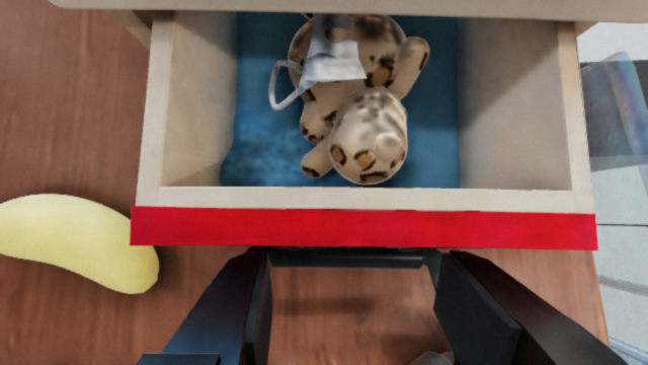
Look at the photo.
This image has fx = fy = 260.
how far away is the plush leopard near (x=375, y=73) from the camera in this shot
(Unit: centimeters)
8.7 centimeters

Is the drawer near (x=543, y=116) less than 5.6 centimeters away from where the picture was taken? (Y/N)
N

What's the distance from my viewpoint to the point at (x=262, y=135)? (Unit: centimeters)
11.4 centimeters

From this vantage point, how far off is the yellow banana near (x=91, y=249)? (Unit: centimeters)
11.7 centimeters

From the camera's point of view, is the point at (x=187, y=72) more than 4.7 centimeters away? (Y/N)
Y

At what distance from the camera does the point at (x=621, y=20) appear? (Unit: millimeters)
61 millimeters

